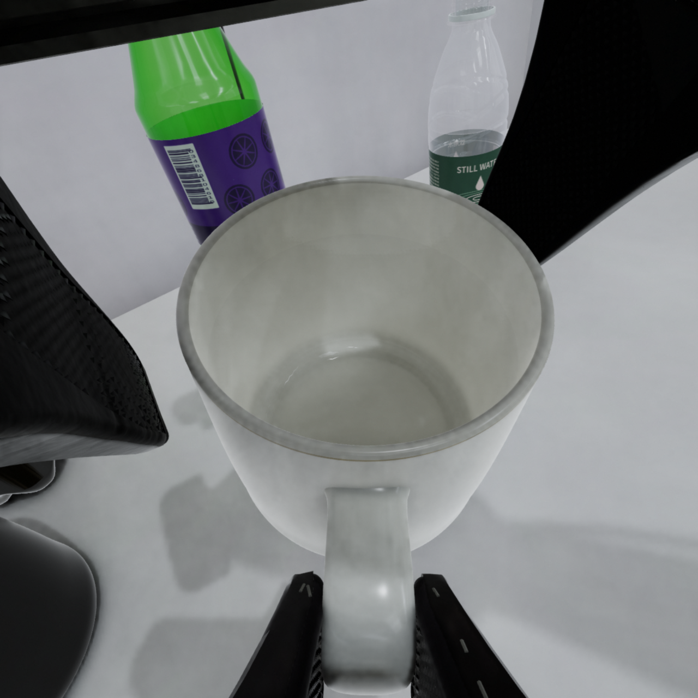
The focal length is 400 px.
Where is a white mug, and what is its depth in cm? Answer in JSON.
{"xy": [313, 365], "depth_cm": 17.6}
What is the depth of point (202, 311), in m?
0.10
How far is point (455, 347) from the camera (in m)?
0.15
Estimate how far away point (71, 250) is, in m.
0.33
